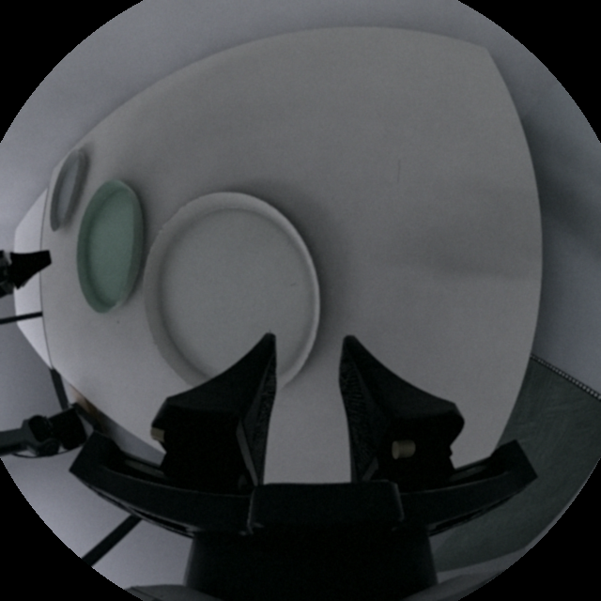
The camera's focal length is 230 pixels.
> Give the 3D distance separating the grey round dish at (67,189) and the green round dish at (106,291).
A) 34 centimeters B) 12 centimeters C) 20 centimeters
A) 34 centimeters
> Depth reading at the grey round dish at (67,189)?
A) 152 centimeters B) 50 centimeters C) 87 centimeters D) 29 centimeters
D) 29 centimeters
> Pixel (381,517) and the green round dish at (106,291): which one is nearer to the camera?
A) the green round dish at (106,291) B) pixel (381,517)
B) pixel (381,517)
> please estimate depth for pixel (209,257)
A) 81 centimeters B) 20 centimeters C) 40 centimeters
B) 20 centimeters
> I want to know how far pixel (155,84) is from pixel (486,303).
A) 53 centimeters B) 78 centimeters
A) 53 centimeters
